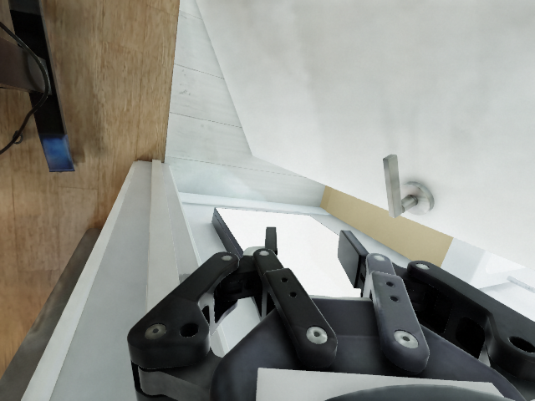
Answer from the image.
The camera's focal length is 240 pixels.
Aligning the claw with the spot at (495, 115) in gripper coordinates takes 24.8 centimeters to the right and 9.6 centimeters up.
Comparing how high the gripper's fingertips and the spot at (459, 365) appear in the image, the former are higher.
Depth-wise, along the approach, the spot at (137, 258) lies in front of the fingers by 15.4 centimeters.
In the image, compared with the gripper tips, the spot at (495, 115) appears higher.
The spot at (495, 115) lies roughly 30.7 centimeters from the fingertips.
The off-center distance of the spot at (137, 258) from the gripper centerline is 22.3 centimeters to the left.
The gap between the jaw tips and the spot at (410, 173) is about 36.6 centimeters.
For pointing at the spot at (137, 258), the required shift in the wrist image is down.
